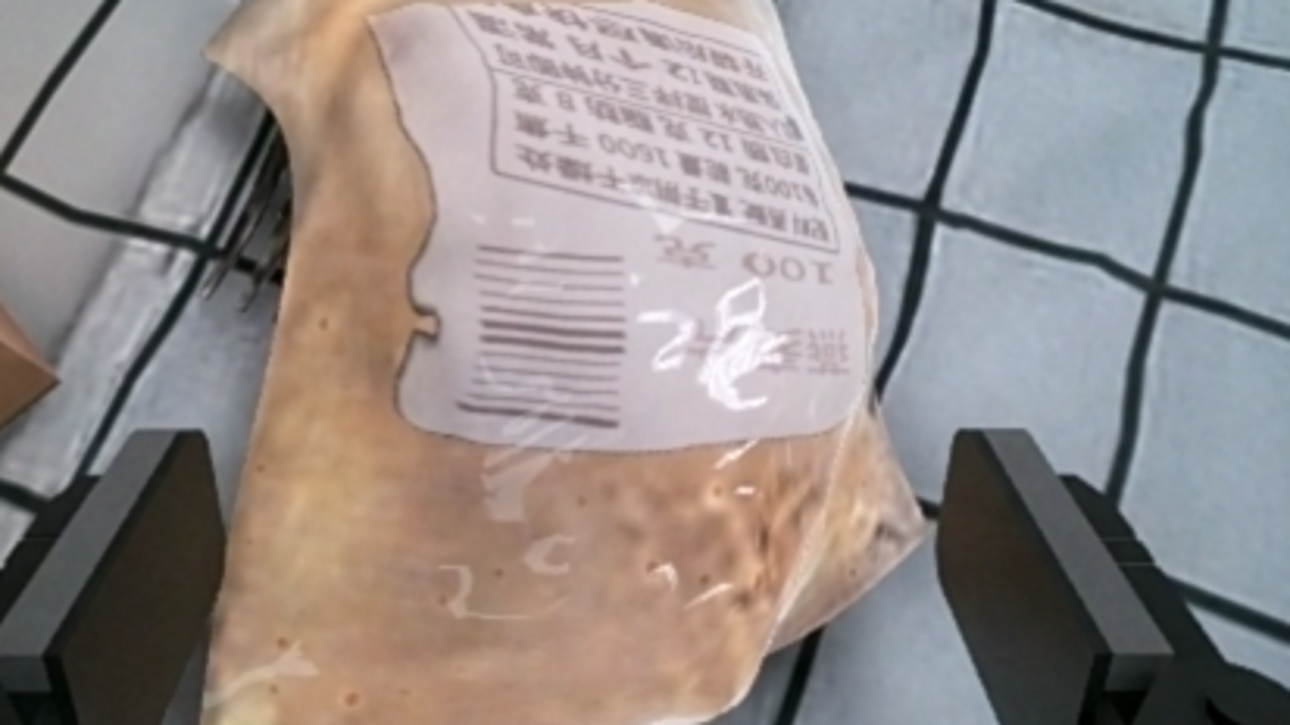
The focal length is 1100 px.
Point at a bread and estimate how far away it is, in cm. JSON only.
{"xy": [632, 220], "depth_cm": 12.4}
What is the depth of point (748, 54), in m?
0.154
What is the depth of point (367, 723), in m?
0.127
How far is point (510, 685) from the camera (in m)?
0.120
